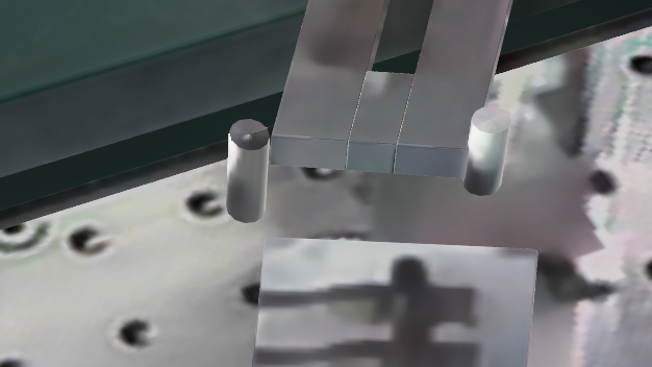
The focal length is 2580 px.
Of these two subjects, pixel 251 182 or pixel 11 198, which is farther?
pixel 11 198

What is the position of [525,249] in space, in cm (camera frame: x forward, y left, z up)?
(48.0, -3.7, -1.2)

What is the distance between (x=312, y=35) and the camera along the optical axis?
482 millimetres

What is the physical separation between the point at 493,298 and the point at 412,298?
15mm

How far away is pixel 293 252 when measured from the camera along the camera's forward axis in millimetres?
476

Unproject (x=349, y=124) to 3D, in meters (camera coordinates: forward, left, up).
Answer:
(0.467, -0.004, 0.011)

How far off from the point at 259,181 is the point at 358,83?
0.029 meters

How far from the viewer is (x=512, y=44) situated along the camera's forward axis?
1.926 feet

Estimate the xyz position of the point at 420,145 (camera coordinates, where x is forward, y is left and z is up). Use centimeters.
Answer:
(46.5, -1.7, 0.7)

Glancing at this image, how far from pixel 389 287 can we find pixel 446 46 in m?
0.047

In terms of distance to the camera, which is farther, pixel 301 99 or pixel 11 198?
pixel 11 198

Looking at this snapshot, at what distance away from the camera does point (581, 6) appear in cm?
58.9

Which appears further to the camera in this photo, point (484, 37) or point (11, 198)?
point (11, 198)

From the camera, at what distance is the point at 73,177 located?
551 millimetres

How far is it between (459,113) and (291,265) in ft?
0.137

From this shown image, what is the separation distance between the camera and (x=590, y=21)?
0.594 meters

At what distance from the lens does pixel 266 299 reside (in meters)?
0.468

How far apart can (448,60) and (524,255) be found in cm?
3.9

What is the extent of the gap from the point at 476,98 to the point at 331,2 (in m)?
0.035

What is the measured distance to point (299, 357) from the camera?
46.0 centimetres

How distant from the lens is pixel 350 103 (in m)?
0.471
